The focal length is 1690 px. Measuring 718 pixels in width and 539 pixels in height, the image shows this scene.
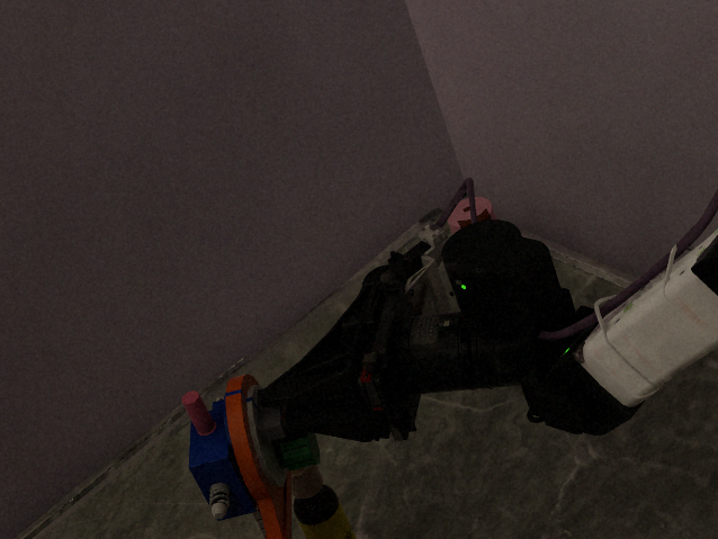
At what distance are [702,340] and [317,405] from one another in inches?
12.75

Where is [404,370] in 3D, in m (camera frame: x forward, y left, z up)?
(1.212, -0.033, -0.073)

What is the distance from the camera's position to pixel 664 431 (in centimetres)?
148.1

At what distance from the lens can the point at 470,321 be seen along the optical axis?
1.173 meters

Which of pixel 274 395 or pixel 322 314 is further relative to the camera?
pixel 322 314

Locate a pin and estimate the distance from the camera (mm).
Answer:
[196, 411], 1215 mm

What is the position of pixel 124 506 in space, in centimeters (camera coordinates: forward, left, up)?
(162.3, 22.5, -22.8)

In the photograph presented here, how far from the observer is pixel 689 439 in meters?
1.465

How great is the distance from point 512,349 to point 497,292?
58mm

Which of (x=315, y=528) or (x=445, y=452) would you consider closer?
(x=315, y=528)

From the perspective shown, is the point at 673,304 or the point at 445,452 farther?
the point at 445,452

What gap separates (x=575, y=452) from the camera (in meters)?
1.495

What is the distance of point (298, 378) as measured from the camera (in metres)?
1.231

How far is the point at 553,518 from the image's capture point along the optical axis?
4.736 feet

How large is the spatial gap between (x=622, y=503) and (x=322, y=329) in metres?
0.426

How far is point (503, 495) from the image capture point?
1481 millimetres

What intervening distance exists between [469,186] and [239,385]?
0.745 feet

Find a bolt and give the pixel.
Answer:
[222, 488]

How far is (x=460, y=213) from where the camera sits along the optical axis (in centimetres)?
163.2
